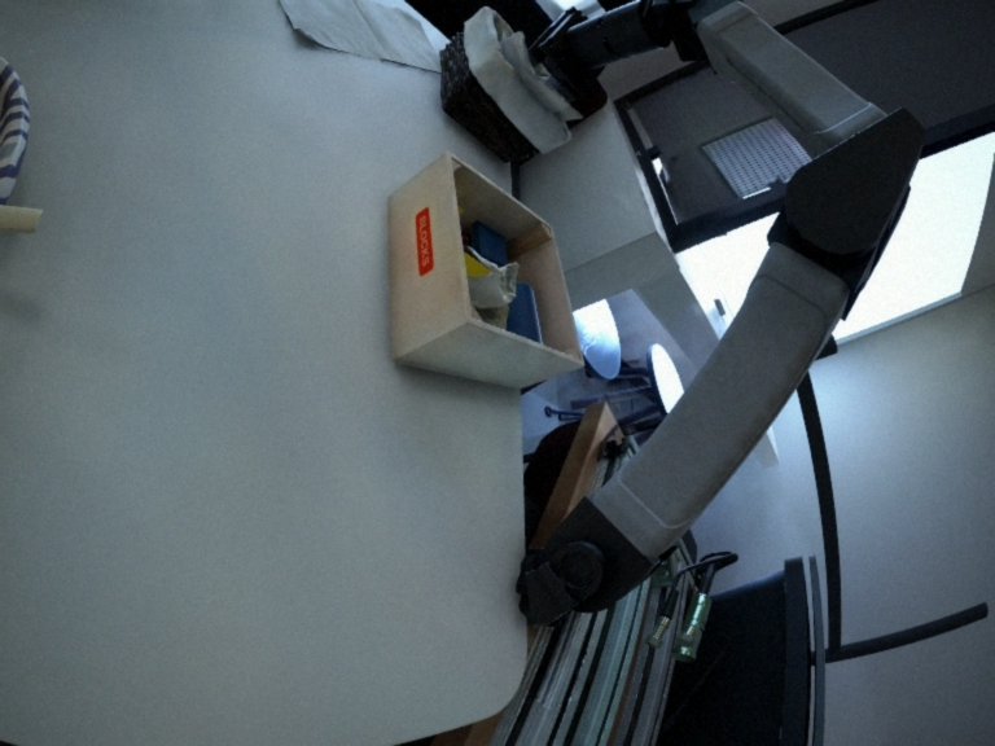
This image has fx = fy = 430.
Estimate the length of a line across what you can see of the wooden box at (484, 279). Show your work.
Real size ≈ 15.2 cm
Edges: (480, 173), (488, 381)
Size in the image = √((488 - 480)² + (381 - 173)²) = 208 px
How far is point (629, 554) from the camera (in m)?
0.23
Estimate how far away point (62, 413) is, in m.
0.10
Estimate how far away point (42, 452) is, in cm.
9.3
